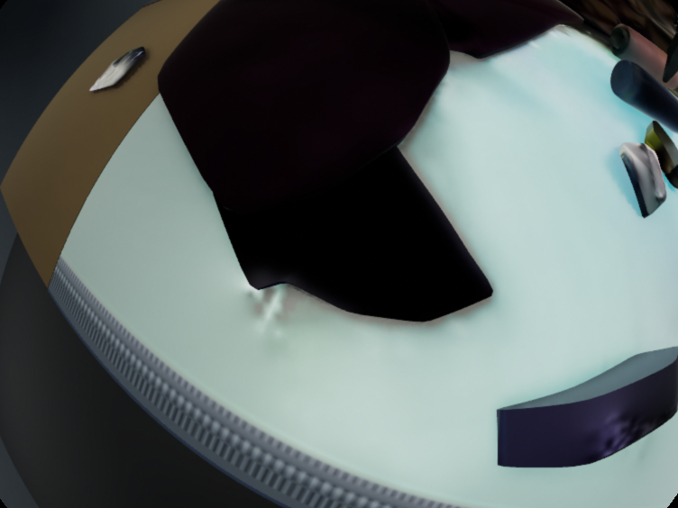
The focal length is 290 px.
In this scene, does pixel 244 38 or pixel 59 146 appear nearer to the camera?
pixel 244 38

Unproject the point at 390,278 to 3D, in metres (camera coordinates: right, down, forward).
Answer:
(0.024, 0.011, 0.130)

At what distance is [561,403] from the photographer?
0.276 feet

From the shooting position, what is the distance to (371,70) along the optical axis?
15.0 centimetres

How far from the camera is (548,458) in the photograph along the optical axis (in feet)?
0.26

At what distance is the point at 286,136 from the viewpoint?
14.6cm

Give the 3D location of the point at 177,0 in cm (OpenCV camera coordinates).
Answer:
(-33.9, -53.4, 36.5)

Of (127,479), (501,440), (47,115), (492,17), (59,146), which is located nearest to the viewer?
(501,440)

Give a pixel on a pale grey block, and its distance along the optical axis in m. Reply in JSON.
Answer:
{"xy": [648, 174], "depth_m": 0.115}

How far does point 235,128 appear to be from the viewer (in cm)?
15.6

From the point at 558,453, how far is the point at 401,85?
0.676 feet

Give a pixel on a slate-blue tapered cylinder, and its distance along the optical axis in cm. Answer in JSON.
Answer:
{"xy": [614, 83], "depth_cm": 14.7}

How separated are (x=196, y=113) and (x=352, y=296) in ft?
0.55

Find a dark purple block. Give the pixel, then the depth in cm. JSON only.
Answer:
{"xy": [614, 419], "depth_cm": 6.5}

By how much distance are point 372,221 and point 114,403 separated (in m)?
1.41

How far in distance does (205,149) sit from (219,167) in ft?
0.07

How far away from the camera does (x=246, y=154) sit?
0.15 m

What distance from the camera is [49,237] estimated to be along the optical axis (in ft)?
0.62

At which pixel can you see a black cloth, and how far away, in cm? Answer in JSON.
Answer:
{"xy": [320, 251], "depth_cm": 13.9}

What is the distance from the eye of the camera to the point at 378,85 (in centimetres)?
14.6

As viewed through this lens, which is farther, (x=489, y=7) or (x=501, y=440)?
(x=489, y=7)
